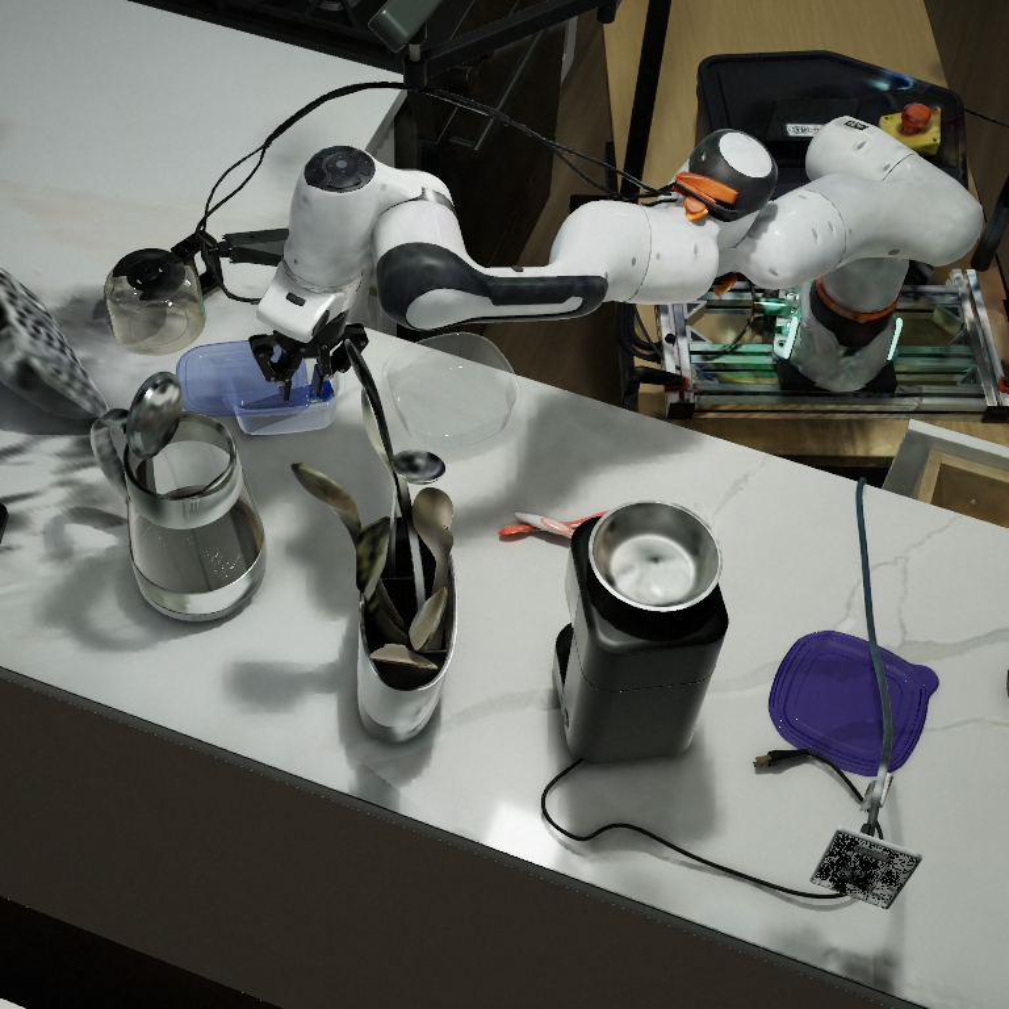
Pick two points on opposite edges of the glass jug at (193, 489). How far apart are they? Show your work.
Actual size ~ 13.6 cm
Opposite edges: (127, 512), (244, 473)
Apparent size = sqrt((244 - 127)**2 + (512 - 473)**2) = 123 px
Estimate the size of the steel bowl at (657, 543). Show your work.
Actual size ~ 13.5 cm
Opposite edges: (588, 555), (722, 555)
Apparent size = 722 - 588 = 134 px
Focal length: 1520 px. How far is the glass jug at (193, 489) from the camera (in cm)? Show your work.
Depth = focal length * actual size / apparent size = 1520 * 13.6 / 123 = 168.1 cm
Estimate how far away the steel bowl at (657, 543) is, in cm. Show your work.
Depth = focal length * actual size / apparent size = 1520 * 13.5 / 134 = 153.1 cm
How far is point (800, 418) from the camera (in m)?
2.24
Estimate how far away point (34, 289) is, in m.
2.06
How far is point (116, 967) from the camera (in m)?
2.44
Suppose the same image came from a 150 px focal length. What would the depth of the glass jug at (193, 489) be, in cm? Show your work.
Depth = focal length * actual size / apparent size = 150 * 13.6 / 123 = 16.6 cm
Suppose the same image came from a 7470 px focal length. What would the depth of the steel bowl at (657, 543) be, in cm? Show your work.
Depth = focal length * actual size / apparent size = 7470 * 13.5 / 134 = 752.6 cm
